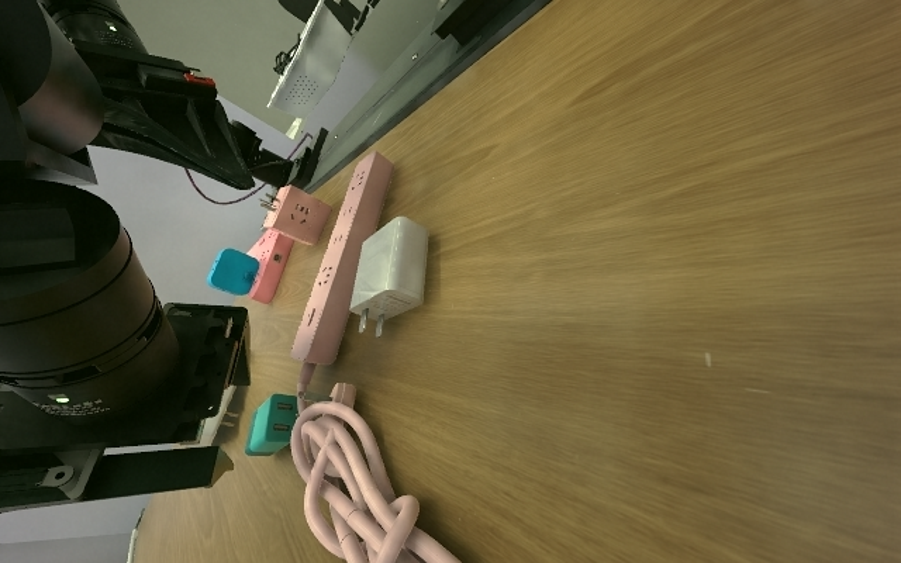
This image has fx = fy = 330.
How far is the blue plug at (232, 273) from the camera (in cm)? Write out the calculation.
Physical size ≈ 6.6 cm
Opposite edges: (225, 292), (241, 252)
Apparent size = √((241 − 225)² + (292 − 252)²) = 43 px
Depth = focal length × physical size / apparent size = 330 × 6.6 / 43 = 50.7 cm
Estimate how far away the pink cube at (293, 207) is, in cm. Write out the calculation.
Physical size ≈ 6.3 cm
Opposite edges: (282, 234), (301, 190)
Apparent size = √((301 − 282)² + (234 − 190)²) = 48 px
Depth = focal length × physical size / apparent size = 330 × 6.3 / 48 = 43.3 cm
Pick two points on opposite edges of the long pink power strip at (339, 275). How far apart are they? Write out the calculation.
Physical size ≈ 21.7 cm
Opposite edges: (303, 384), (380, 153)
Apparent size = √((380 − 303)² + (384 − 153)²) = 243 px
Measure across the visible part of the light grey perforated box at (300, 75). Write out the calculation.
Physical size ≈ 30.3 cm
Opposite edges: (275, 108), (340, 23)
Apparent size = √((340 − 275)² + (108 − 23)²) = 107 px
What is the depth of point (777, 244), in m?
0.092
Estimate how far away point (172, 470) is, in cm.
18.0
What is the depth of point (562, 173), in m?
0.161
